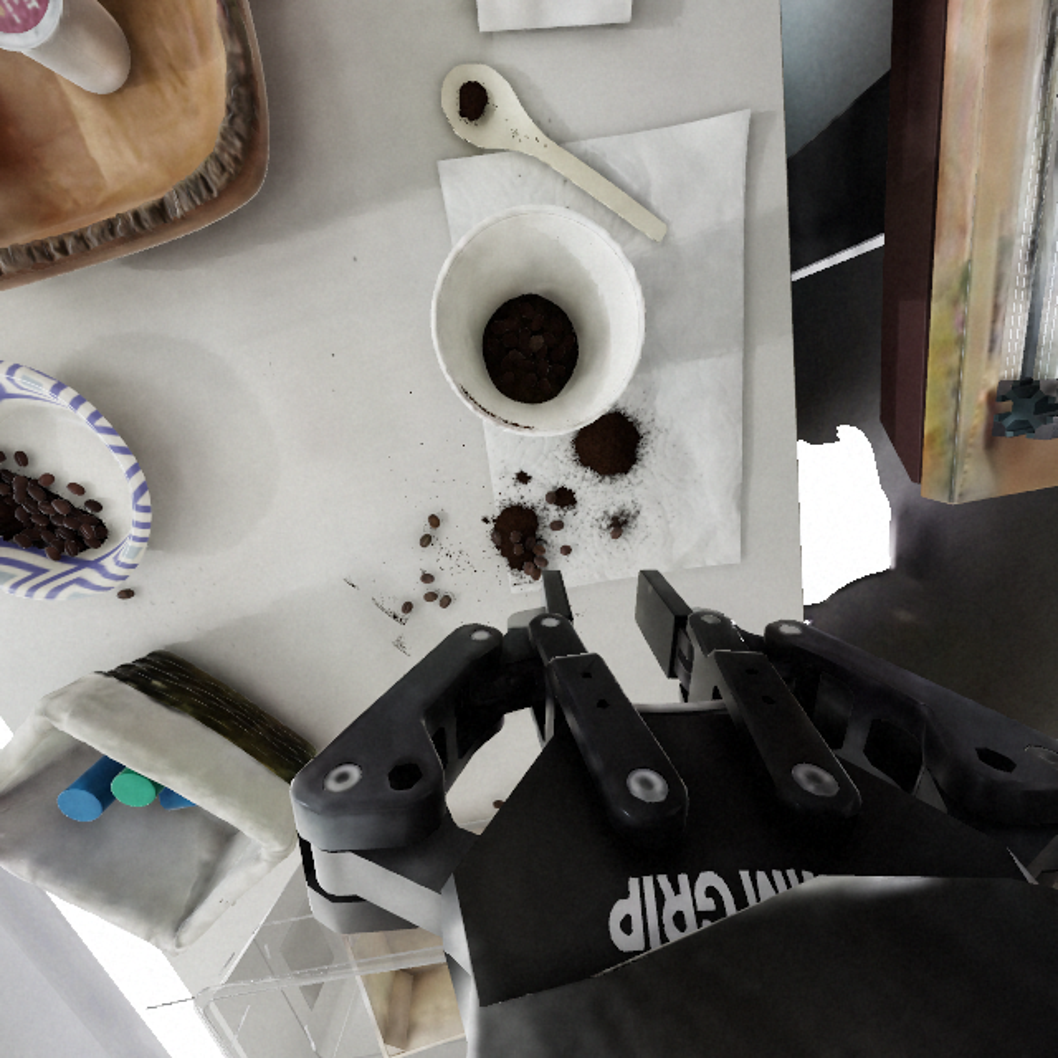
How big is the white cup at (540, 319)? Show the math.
Real span: about 8.8 cm
Edge pixels: (431, 319), (646, 319)
Apparent span = 646 - 431 = 215 px
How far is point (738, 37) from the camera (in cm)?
25.3
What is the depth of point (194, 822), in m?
0.382
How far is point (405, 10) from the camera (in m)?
0.245
